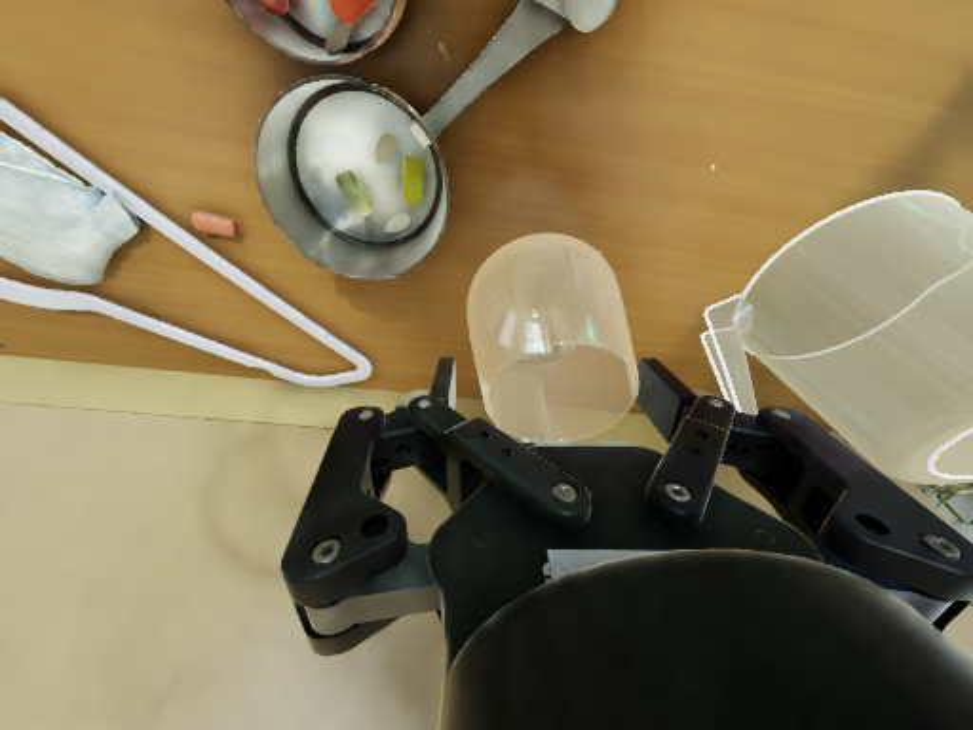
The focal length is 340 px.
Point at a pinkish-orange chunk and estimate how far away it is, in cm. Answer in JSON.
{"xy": [208, 223], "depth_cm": 20.1}
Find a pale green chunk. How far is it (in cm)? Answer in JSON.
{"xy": [356, 189], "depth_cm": 18.2}
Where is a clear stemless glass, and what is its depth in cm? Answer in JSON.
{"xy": [523, 303], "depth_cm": 15.0}
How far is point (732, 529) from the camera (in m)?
0.075
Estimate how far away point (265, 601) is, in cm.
20.0
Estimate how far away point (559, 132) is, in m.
0.177
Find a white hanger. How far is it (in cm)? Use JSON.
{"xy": [284, 308], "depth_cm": 24.2}
